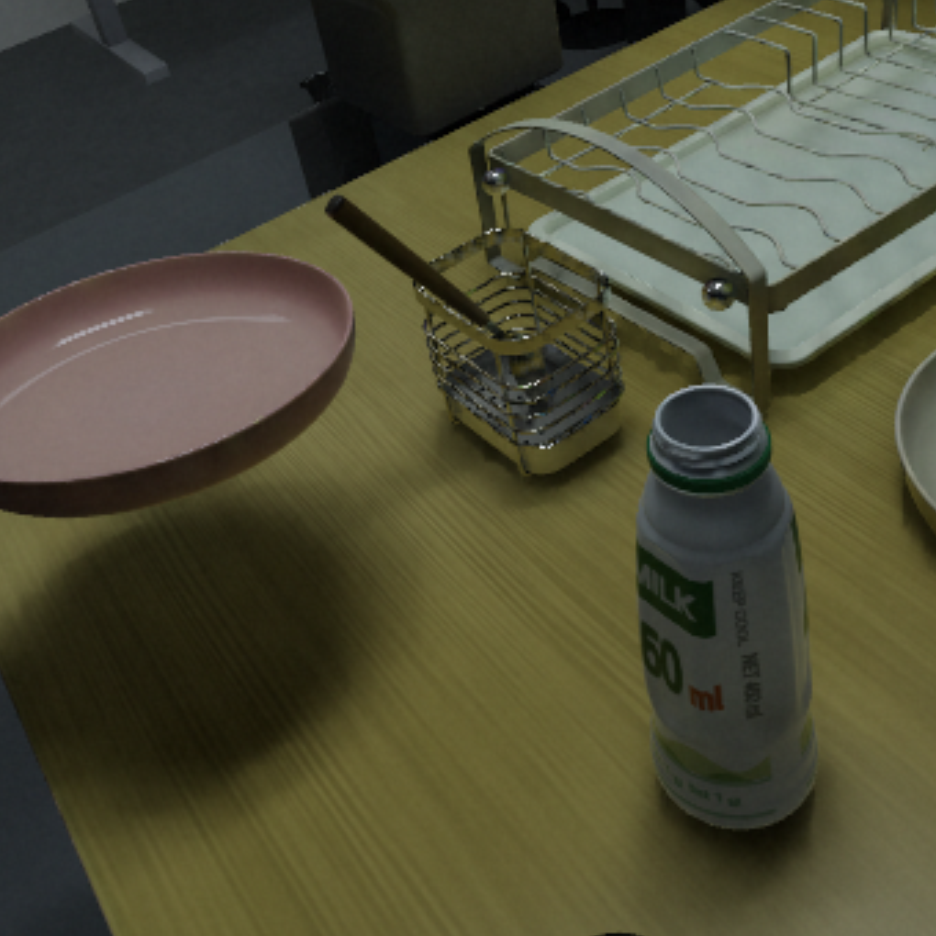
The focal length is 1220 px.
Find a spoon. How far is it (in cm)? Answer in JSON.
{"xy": [422, 276], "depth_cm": 64.3}
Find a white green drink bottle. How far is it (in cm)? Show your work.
Pixel: (752, 573)
Edge pixels: (638, 613), (806, 600)
Size in the image = √((806 − 638)² + (613 − 600)²) = 169 px
Real size ≈ 6.0 cm
Depth = focal length × real size / size in the image = 1220 × 6.0 / 169 = 43.3 cm
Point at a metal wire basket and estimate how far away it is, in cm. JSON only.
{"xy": [549, 439], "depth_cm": 68.9}
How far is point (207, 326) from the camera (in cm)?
64.6
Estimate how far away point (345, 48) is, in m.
1.097
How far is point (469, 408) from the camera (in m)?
0.697
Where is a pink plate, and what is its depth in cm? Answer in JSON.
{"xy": [108, 428], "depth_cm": 57.1}
